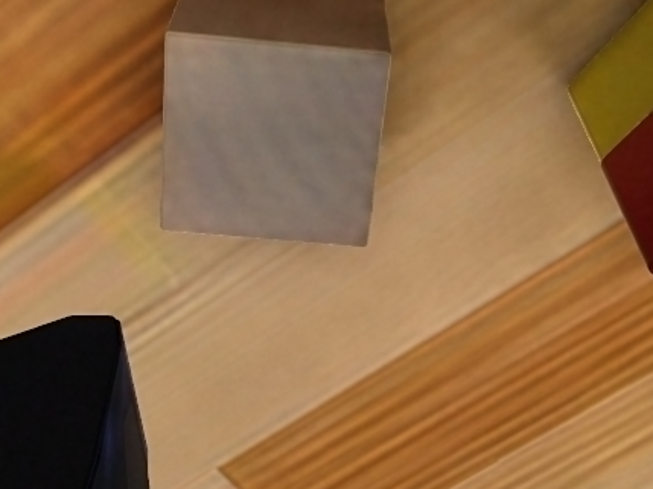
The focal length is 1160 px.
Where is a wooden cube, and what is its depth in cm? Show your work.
Position in the image: (241, 60)
Edges: (163, 98), (383, 116)
Apparent size = sqrt((383 - 163)**2 + (116 - 98)**2) = 221 px
Physical size ~ 2.9 cm
Distance = focal length * physical size / apparent size = 1160 * 2.9 / 221 = 15.2 cm
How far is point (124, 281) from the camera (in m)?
0.201
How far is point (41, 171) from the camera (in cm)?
19.0
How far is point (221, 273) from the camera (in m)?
0.200
